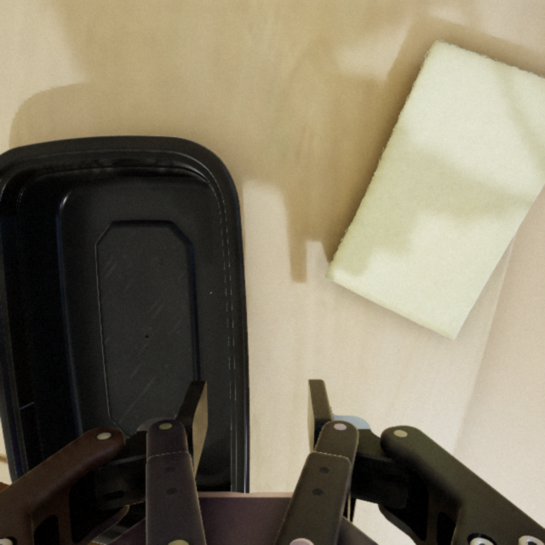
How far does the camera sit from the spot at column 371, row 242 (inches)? 8.1 in
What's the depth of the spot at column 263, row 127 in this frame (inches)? 9.2 in
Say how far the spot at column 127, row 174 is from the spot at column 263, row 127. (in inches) 3.1 in
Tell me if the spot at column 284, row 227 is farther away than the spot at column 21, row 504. Yes
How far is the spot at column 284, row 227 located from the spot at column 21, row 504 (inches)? 6.7 in
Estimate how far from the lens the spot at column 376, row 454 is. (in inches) 5.3 in
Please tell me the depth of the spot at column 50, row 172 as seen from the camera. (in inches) 9.3 in
